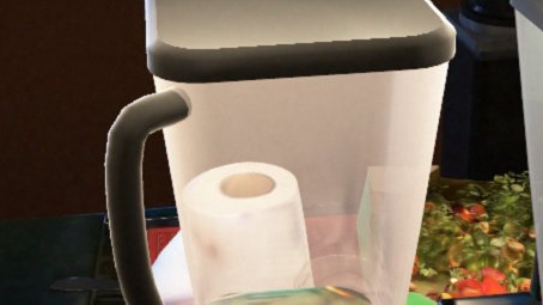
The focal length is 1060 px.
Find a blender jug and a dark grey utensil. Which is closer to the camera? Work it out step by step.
Blender jug: at (327, 139), depth ≈ 53.9 cm
Dark grey utensil: at (99, 285), depth ≈ 106.7 cm
Compare the depths: 53.9 < 106.7
Closer to the camera: blender jug
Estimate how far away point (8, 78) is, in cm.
236.3
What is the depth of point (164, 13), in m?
0.575
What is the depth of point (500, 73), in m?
1.475
